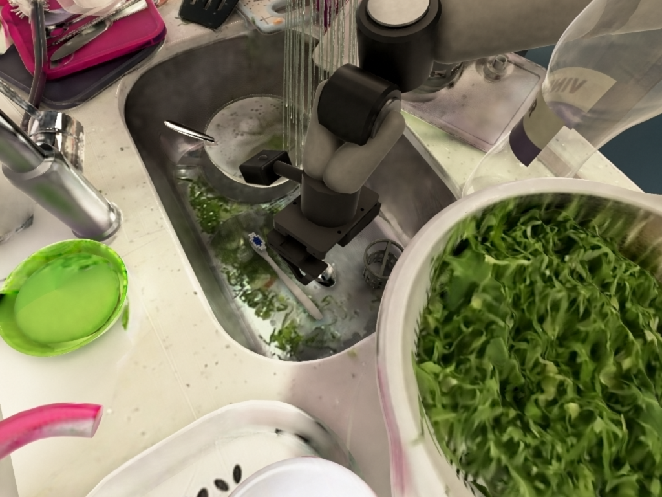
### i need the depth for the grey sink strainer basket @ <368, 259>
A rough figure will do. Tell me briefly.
Close to 50 cm.

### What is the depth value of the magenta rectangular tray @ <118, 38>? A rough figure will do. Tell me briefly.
Somewhere near 46 cm.

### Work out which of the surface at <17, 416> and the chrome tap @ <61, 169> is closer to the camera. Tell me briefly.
It's the surface at <17, 416>.

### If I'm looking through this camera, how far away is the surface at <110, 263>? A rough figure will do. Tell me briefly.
That's 32 cm.

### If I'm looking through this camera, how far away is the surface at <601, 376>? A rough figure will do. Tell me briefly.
Its depth is about 23 cm.

